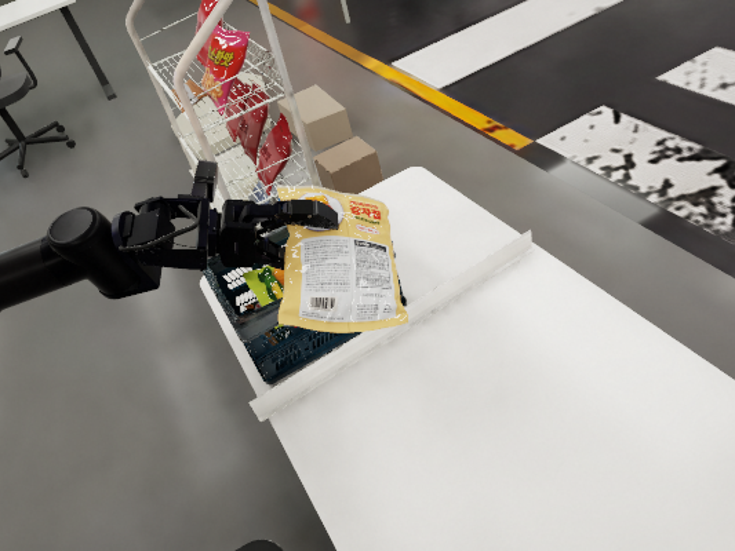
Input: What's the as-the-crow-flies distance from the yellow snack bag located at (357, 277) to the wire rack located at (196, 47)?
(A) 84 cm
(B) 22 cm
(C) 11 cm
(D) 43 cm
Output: (A)
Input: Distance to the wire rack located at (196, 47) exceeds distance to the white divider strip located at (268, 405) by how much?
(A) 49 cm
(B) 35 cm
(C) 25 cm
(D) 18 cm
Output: (B)
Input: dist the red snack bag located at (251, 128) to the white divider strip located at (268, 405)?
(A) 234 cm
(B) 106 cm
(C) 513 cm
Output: (B)
